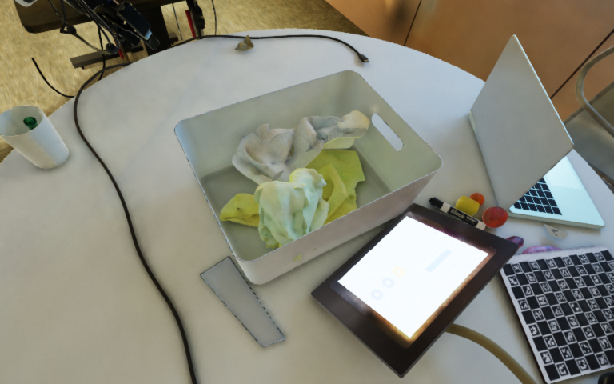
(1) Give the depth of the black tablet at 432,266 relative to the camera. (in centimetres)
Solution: 53.4
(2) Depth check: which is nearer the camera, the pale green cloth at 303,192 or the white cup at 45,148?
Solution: pale green cloth
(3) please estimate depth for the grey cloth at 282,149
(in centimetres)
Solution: 62.0
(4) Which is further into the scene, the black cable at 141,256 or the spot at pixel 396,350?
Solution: black cable at 141,256
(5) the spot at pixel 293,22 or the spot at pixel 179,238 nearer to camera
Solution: spot at pixel 179,238
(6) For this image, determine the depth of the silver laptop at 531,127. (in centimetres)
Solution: 60.8
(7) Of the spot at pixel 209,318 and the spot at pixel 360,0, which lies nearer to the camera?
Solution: spot at pixel 209,318
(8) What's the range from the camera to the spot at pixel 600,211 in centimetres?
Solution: 72.4
